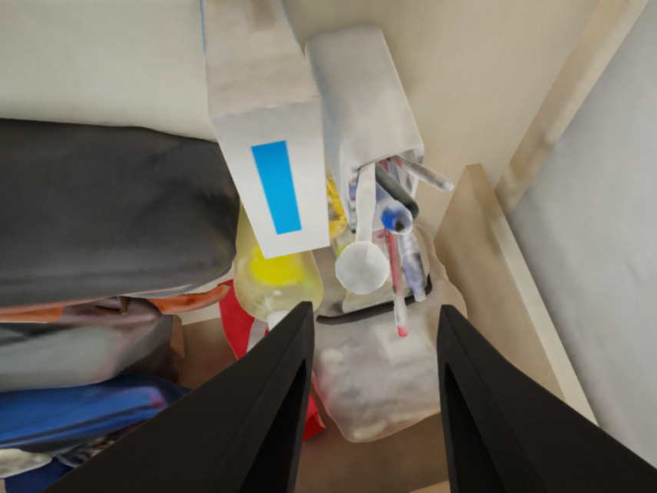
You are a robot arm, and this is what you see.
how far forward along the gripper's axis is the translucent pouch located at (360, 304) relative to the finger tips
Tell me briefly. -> Approximately 24.9cm.
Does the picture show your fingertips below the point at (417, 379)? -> No.
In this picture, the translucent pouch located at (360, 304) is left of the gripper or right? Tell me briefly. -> Confirmed: left.
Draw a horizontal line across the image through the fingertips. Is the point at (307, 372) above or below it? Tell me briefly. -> In the image, the point at (307, 372) is below the fingertips.
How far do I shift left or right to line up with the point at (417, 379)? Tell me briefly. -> 3.9cm to the right, roughly.
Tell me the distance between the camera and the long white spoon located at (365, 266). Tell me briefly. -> The long white spoon located at (365, 266) sits about 13.2cm away.
